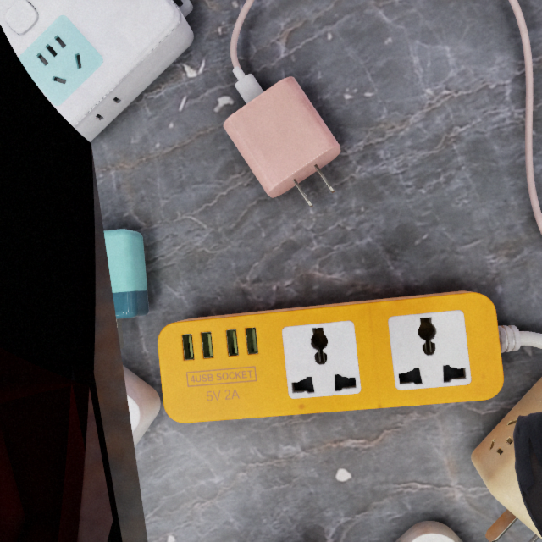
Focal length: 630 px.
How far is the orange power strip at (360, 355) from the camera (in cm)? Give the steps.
Physical span ≈ 17.1 cm
Edge pixels: (161, 373), (520, 341)
Span in pixels = sqrt((520 - 161)^2 + (373 - 341)^2) = 360 px
Distance = focal length * physical span / span in pixels = 630 * 17.1 / 360 = 29.9 cm
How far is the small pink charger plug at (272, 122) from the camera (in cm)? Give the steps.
Physical span ≈ 6.6 cm
Edge pixels: (235, 67), (308, 176)
Span in pixels = sqrt((308 - 235)^2 + (176 - 67)^2) = 131 px
Distance = focal length * physical span / span in pixels = 630 * 6.6 / 131 = 31.7 cm
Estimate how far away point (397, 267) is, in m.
0.32
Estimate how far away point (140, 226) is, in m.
0.34
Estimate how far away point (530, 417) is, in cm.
11.8
